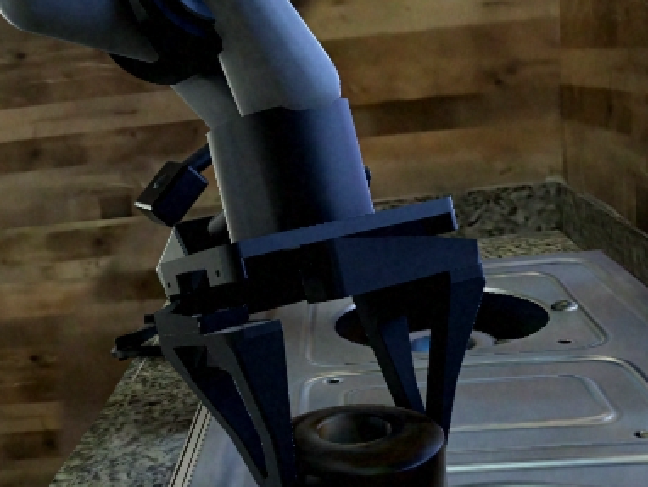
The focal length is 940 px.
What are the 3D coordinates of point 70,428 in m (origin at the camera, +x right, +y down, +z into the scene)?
(-0.442, 0.323, 1.599)

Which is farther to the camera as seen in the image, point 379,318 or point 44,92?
point 44,92

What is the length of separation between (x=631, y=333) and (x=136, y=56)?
0.426 metres

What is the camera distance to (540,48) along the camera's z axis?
1472mm

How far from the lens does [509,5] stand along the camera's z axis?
1.460 metres

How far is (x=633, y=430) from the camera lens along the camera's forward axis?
0.498m

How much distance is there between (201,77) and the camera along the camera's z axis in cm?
36.3

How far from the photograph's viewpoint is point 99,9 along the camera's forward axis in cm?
32.1

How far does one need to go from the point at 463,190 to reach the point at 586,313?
831mm

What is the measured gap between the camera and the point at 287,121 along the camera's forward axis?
0.340 meters

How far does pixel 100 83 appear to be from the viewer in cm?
148.3

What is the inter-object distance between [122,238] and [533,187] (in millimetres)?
666

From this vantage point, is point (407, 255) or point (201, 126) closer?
point (407, 255)

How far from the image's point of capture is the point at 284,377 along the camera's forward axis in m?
0.323

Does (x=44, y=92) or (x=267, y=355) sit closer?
(x=267, y=355)

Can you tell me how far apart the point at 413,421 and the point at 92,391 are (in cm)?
130.6

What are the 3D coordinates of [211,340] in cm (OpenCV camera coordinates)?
(-3.9, 3.3, 32.0)
